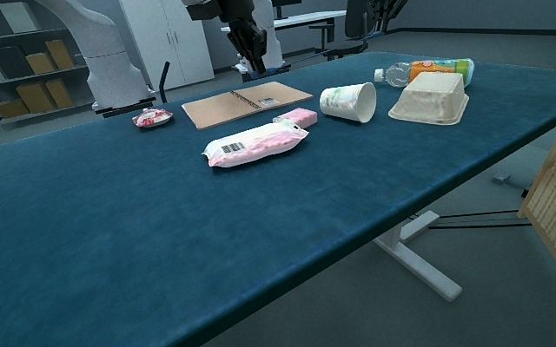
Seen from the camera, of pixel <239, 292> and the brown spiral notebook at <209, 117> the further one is the brown spiral notebook at <209, 117>.
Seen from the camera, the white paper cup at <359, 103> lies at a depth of fifty-five centimetres.
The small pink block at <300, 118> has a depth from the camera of fifty-one centimetres.
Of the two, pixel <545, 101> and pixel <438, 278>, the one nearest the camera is pixel <545, 101>.
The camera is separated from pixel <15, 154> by fifty-eight centimetres.
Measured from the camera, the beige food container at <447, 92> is forty-six centimetres away.
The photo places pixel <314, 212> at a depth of thirty-two centimetres.
